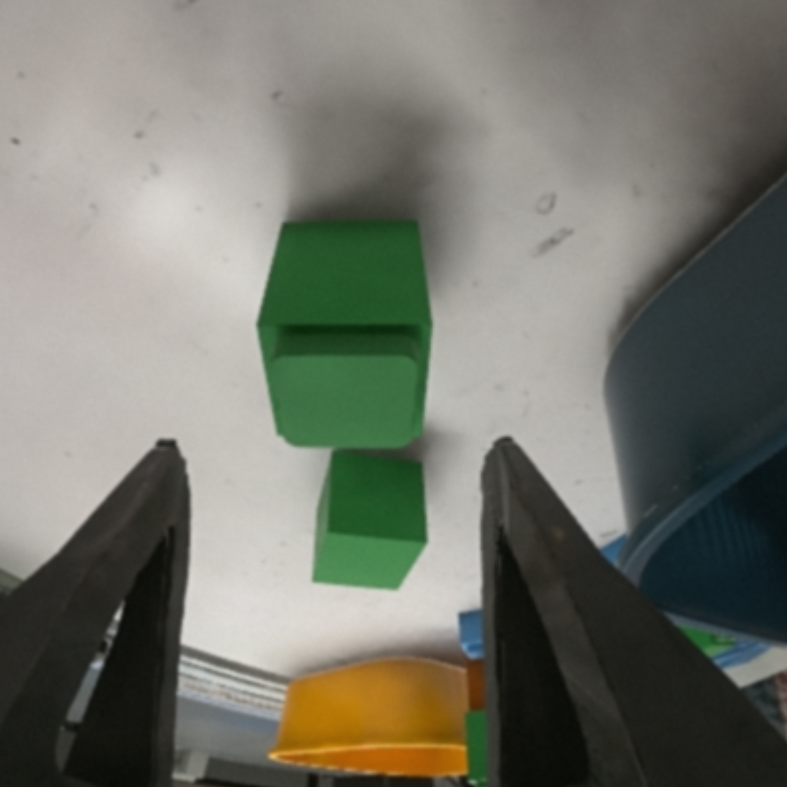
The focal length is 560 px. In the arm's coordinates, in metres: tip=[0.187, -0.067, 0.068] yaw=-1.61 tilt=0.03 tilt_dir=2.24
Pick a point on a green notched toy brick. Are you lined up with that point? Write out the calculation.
Green notched toy brick: pixel (339, 377)
Where the gripper would land: (338, 413)
Gap right in the picture ~ 0.001 m
Gap up in the picture ~ 0.009 m
Picture right, in the arm's axes = (cos(yaw), sin(yaw)) = (cos(-1.61), sin(-1.61)) = (-0.039, -0.999)
Picture up, in the arm's axes = (-sin(yaw), cos(yaw)) = (0.999, -0.039)
Move = gap right * picture right + gap up * picture up = 0.001 * (-0.039, -0.999) + 0.009 * (0.999, -0.039) = (0.009, -0.001) m
Goal = tip + move = (0.187, -0.067) + (0.009, -0.001) = (0.196, -0.068) m
Distance to move = sqrt(0.009**2 + (-0.001)**2) = 0.009 m
Lined up (within 0.02 m)? 0.009 < 0.02, so yes
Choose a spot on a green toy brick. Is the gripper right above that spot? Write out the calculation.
Green toy brick: pixel (393, 525)
Where the gripper would land: (338, 413)
Gap right in the picture ~ 0.015 m
Gap up in the picture ~ -0.072 m
Picture right, in the arm's axes = (cos(yaw), sin(yaw)) = (cos(-1.61), sin(-1.61)) = (-0.039, -0.999)
Picture up, in the arm's axes = (-sin(yaw), cos(yaw)) = (0.999, -0.039)
Move = gap right * picture right + gap up * picture up = 0.015 * (-0.039, -0.999) + (-0.072) * (0.999, -0.039) = (-0.073, -0.012) m
Goal = tip + move = (0.187, -0.067) + (-0.073, -0.012) = (0.114, -0.079) m
Distance to move = sqrt((-0.073)**2 + (-0.012)**2) = 0.074 m
Lined up (within 0.02 m)? 0.074 >= 0.02, so no
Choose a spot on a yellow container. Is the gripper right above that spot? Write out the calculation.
Yellow container: pixel (387, 695)
Where the gripper would land: (338, 413)
Gap right in the picture ~ 0.023 m
Gap up in the picture ~ -0.283 m
Picture right, in the arm's axes = (cos(yaw), sin(yaw)) = (cos(-1.61), sin(-1.61)) = (-0.039, -0.999)
Picture up, in the arm's axes = (-sin(yaw), cos(yaw)) = (0.999, -0.039)
Move = gap right * picture right + gap up * picture up = 0.023 * (-0.039, -0.999) + (-0.283) * (0.999, -0.039) = (-0.284, -0.012) m
Goal = tip + move = (0.187, -0.067) + (-0.284, -0.012) = (-0.097, -0.079) m
Distance to move = sqrt((-0.284)**2 + (-0.012)**2) = 0.284 m
Lined up (within 0.02 m)? 0.284 >= 0.02, so no
